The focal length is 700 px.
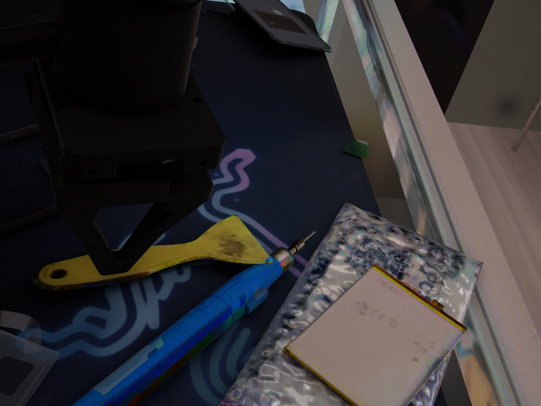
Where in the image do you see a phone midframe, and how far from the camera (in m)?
(41,214), 0.409 m

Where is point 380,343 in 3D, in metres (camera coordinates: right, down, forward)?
(0.059, 0.075, 0.377)

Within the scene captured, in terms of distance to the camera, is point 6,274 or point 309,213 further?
point 309,213

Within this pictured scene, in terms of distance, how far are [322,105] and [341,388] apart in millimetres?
266

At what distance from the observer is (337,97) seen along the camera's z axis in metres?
0.569

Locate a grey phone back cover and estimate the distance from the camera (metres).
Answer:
[252, 0], 0.631 metres

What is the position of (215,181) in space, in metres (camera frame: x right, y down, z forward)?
(-0.037, -0.014, 0.467)

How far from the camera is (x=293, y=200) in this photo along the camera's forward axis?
467 millimetres

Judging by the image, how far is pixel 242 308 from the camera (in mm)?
375

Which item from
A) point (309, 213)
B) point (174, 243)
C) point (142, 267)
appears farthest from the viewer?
point (309, 213)

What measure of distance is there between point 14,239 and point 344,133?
0.254 meters

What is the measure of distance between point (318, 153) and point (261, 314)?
0.157 m

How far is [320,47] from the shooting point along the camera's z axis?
0.609 metres

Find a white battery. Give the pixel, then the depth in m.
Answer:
(377, 348), 0.374 m

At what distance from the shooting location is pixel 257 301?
379mm

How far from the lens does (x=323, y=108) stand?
1.817 feet

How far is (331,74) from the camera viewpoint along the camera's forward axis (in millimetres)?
593

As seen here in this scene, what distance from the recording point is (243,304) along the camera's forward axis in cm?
37.5

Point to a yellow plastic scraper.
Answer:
(240, 249)

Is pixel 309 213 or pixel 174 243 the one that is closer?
pixel 174 243

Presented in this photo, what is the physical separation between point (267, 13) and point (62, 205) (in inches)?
15.24

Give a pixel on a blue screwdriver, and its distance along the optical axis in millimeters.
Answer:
(98, 401), 314 millimeters
